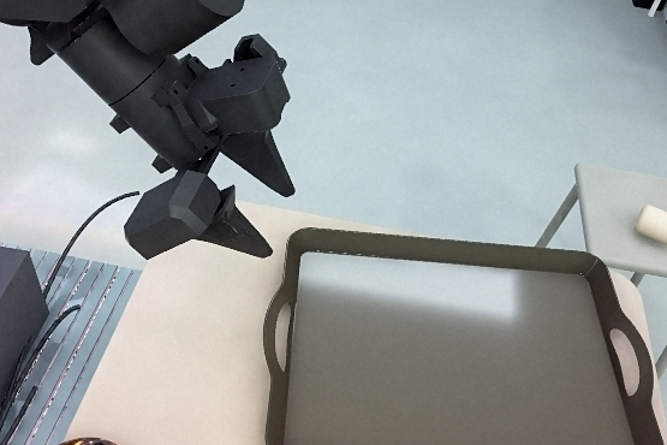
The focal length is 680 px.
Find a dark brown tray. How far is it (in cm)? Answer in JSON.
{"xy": [369, 302], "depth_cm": 78.1}
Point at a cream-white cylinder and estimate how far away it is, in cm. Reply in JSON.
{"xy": [655, 230], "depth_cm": 150.3}
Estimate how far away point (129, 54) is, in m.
0.442
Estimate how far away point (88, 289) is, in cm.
90.0
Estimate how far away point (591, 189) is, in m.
1.640
